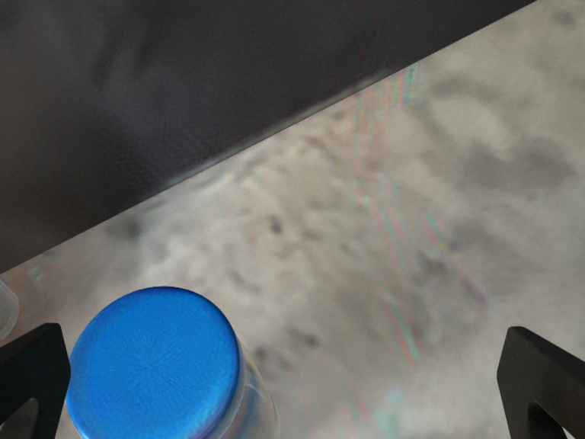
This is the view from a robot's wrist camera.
Out of the spot at pixel x=22, y=195 and the spot at pixel x=558, y=364, closest to the camera is the spot at pixel x=558, y=364.
Out of the spot at pixel x=328, y=94 and the spot at pixel x=147, y=338, closest to the camera is the spot at pixel x=147, y=338.
Out of the spot at pixel x=369, y=35 and the spot at pixel x=93, y=371, closest to the camera is the spot at pixel x=93, y=371.
The picture puts the spot at pixel x=145, y=317 at a depth of 0.19m.
The distance of the spot at pixel x=93, y=371 from the spot at pixel x=328, y=94 is about 0.27m.
